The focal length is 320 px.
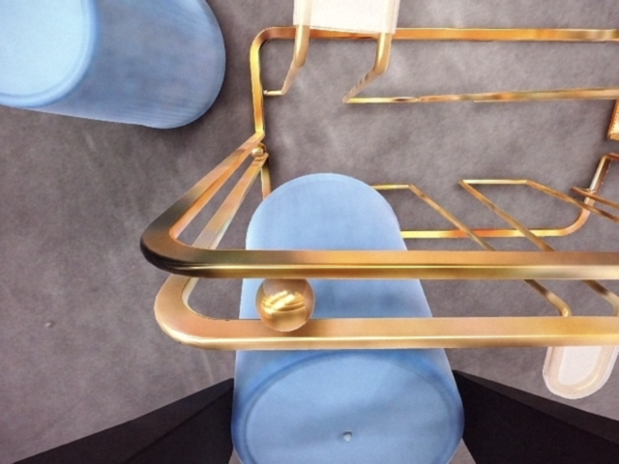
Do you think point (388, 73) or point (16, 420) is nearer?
point (388, 73)

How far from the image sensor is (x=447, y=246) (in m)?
0.240

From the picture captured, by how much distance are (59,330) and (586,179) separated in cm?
40.9

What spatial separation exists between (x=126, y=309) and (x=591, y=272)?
28.2 centimetres

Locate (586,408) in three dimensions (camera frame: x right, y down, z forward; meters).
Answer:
(0.263, 0.168, 0.308)

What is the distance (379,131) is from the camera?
0.208 metres

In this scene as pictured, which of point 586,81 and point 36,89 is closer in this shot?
point 36,89

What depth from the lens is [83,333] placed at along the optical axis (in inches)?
10.27

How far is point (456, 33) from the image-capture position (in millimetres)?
186

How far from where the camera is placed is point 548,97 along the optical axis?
0.103 m

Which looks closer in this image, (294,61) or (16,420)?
(294,61)

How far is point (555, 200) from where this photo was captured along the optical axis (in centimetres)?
22.8

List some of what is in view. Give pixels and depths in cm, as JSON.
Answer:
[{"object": "gold wire cup rack", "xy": [281, 288], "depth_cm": 4.8}]

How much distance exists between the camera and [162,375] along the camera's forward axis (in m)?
0.279

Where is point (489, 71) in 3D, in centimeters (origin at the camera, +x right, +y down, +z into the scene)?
(10.9, -9.8, 19.6)

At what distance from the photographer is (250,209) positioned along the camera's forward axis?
225 mm

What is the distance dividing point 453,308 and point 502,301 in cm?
3.9

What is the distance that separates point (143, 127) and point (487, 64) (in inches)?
8.44
